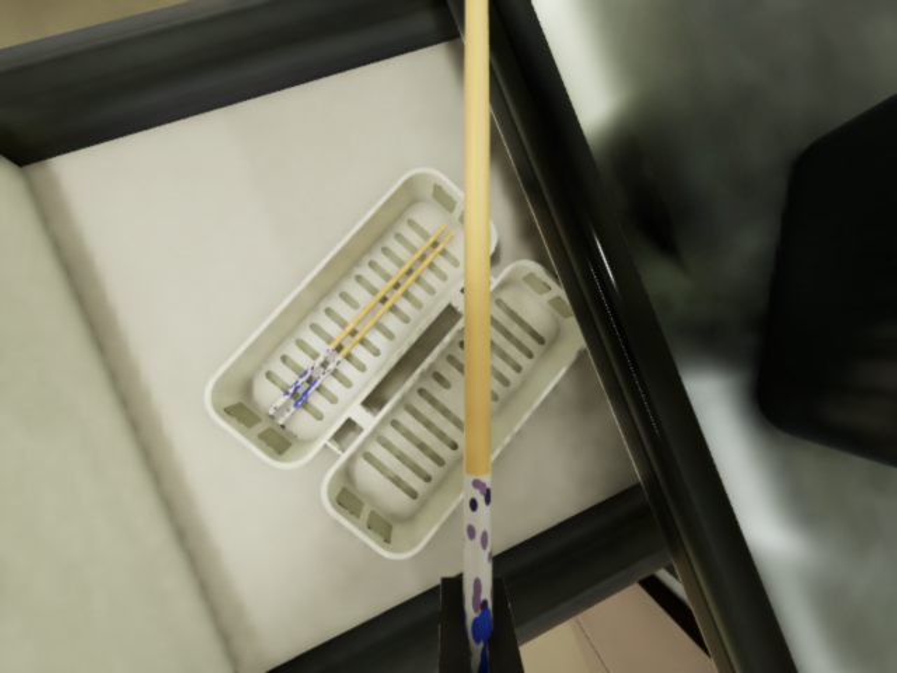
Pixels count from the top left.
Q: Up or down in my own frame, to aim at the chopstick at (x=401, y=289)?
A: The answer is up.
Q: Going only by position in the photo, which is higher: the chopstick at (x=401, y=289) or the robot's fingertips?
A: The chopstick at (x=401, y=289) is higher in the photo.
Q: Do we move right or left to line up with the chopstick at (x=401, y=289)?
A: Left, as far as I can tell.
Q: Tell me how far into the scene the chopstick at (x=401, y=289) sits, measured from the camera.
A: It's about 0.299 metres away.
